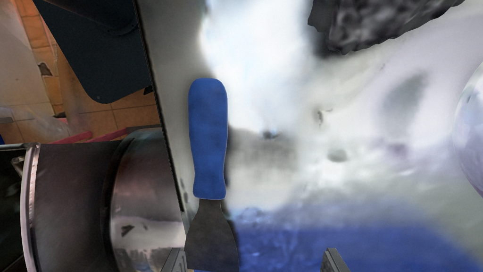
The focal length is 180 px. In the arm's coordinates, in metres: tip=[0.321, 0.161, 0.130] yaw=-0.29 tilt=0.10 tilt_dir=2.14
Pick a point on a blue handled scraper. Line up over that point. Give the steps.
Blue handled scraper: pixel (212, 232)
Spot straight below the gripper: (253, 195)
Gap right in the picture ≈ -0.039 m
Gap up in the picture ≈ -0.040 m
Picture right, in the arm's axes = (cos(yaw), sin(yaw)) = (cos(-0.29), sin(-0.29)) = (0.958, -0.286)
Picture up, in the arm's axes = (-sin(yaw), cos(yaw)) = (0.286, 0.958)
Move = gap right * picture right + gap up * picture up = -0.039 * (0.958, -0.286) + (-0.040) * (0.286, 0.958) = (-0.049, -0.027) m
Goal = tip + move = (0.321, 0.161) + (-0.049, -0.027) = (0.272, 0.134) m
Length of the move = sqrt((-0.049)^2 + (-0.027)^2) = 0.056 m
Lined up to begin with (within 0.02 m)? 0.056 >= 0.02, so no
